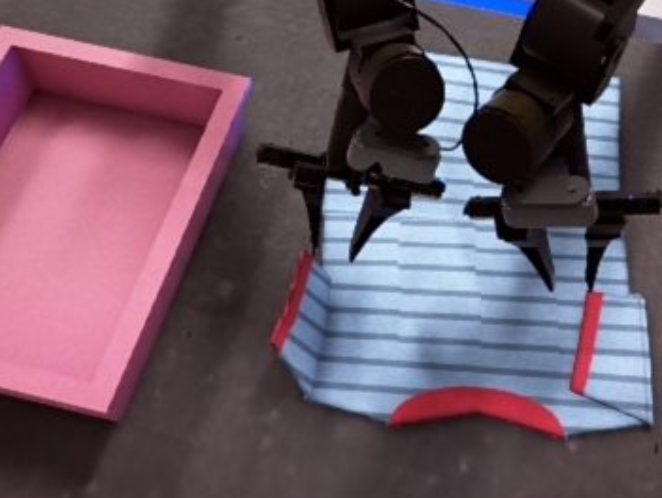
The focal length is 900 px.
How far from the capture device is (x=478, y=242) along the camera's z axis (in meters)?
0.92

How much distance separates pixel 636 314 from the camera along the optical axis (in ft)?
2.85

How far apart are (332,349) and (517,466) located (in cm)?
20.5

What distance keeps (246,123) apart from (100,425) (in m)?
0.36

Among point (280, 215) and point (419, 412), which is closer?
point (419, 412)

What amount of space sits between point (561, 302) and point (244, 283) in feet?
1.04

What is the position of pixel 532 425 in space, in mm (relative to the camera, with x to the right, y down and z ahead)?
(187, 164, 825)

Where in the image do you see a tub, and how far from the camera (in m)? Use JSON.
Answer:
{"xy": [49, 298], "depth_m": 0.918}

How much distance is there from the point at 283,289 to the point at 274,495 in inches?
7.96

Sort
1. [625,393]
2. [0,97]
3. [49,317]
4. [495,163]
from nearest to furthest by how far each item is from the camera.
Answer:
[495,163] → [625,393] → [49,317] → [0,97]

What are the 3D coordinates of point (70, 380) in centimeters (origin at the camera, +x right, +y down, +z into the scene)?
(-21.8, 11.0, 79.7)

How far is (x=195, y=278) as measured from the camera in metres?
0.93

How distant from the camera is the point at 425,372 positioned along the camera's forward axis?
0.86 meters

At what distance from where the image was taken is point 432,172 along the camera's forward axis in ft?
2.41

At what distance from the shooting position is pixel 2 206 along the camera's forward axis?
973 millimetres

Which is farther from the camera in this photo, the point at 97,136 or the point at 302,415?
the point at 97,136

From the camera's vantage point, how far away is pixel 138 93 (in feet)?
3.26

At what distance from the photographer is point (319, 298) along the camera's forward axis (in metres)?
0.88
